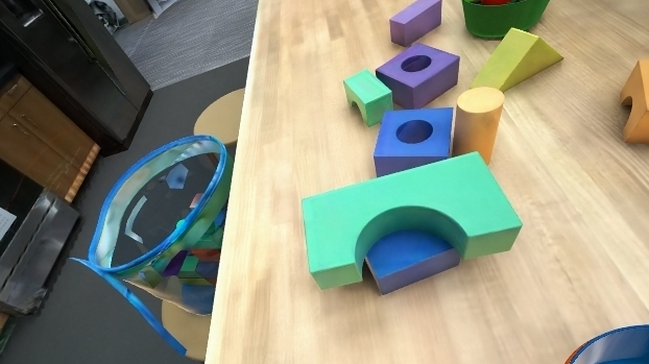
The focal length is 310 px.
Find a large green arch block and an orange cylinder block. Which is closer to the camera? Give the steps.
Large green arch block: pixel (346, 233), depth ≈ 24.5 cm
Orange cylinder block: pixel (480, 123), depth ≈ 28.1 cm
Depths: 24.5 < 28.1
Closer: large green arch block
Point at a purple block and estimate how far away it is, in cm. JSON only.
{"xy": [418, 77], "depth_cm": 38.8}
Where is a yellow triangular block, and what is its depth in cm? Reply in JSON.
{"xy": [514, 54], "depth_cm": 36.1}
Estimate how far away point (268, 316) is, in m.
0.31
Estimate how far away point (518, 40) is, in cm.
35.9
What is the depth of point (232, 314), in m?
0.32
